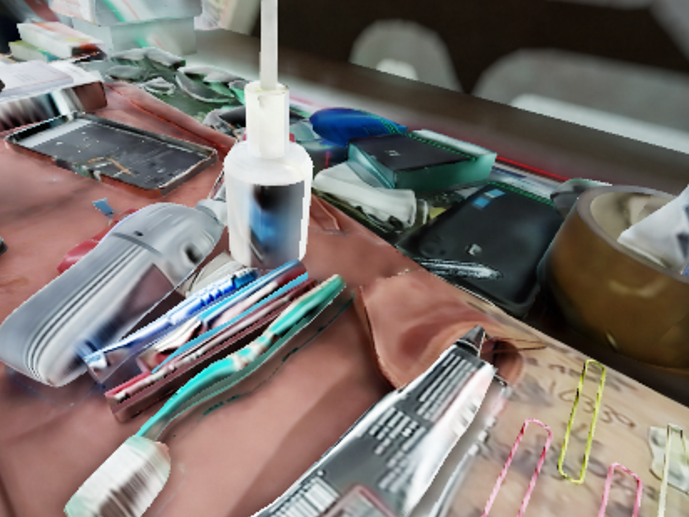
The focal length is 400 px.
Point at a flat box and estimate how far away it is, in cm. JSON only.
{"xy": [460, 161], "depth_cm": 34.8}
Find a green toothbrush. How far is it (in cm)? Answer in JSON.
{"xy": [134, 459], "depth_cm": 14.7}
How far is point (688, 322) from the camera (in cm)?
19.7
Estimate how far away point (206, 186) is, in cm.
32.9
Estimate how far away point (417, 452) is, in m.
0.16
